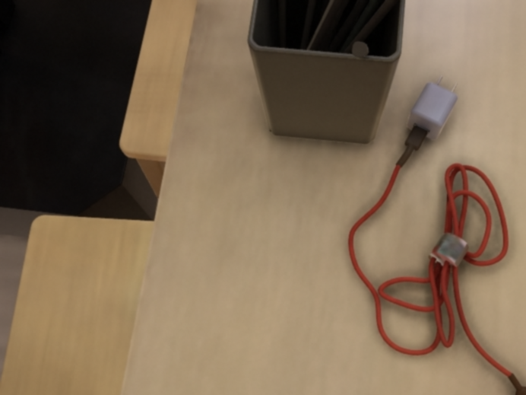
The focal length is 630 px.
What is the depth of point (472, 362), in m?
0.437
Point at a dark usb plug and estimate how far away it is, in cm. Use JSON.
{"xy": [421, 132], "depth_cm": 47.4}
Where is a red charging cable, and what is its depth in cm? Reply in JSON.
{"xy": [448, 243], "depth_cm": 43.6}
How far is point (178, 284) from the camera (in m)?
0.460
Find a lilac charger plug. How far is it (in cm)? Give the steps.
Pixel: (423, 114)
Edge pixels: (418, 98), (450, 114)
Span in pixels = √((450 − 418)² + (114 − 98)²) = 36 px
True span ≈ 2.6 cm
Distance from the camera = focal length × true span ÷ span in pixels = 630 × 2.6 ÷ 36 = 45.5 cm
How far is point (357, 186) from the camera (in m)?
0.478
